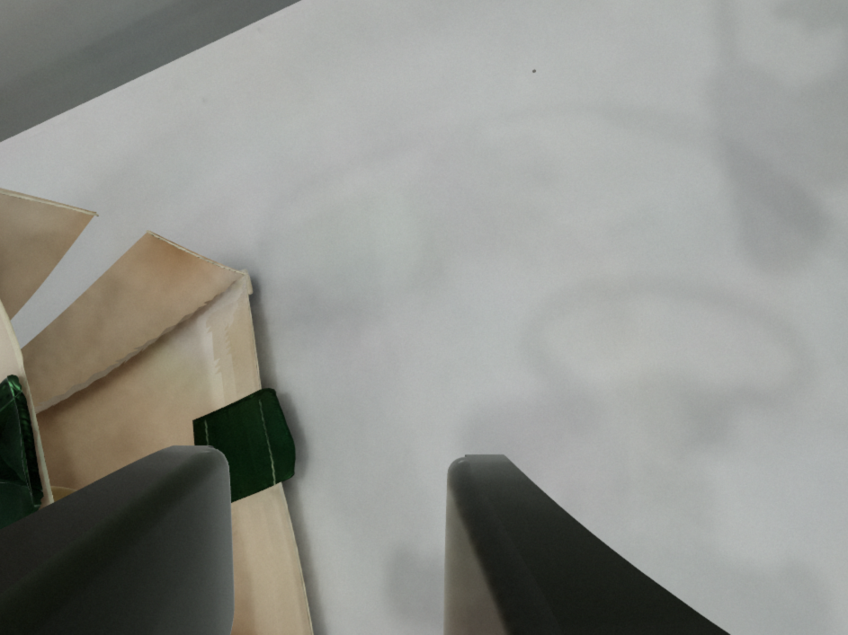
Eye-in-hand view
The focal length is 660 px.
[INFO] jaw alignment to the spot at (x=681, y=165) (centimetres): 12.2 to the right / 3.6 up
[INFO] claw alignment to the spot at (x=687, y=180) (centimetres): 12.4 to the right / 3.0 up
[INFO] tip-to-spot at (x=777, y=612) offset (centimetres): 13.1 to the right / 11.2 down / 13.5 forward
